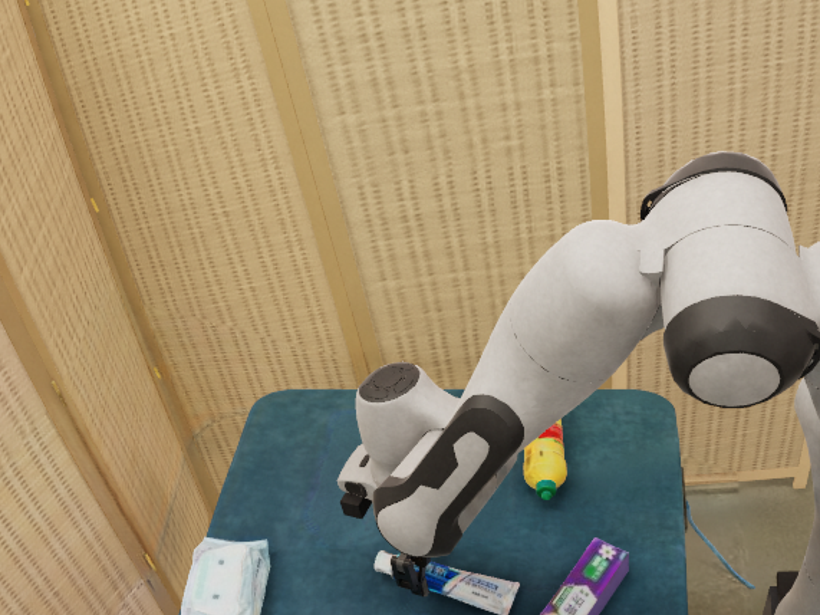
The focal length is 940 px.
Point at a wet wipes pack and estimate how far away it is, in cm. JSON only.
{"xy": [246, 566], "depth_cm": 125.1}
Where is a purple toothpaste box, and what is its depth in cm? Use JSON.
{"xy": [596, 566], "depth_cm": 117.5}
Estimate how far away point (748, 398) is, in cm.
64.2
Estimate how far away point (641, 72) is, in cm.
152.1
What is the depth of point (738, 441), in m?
2.094
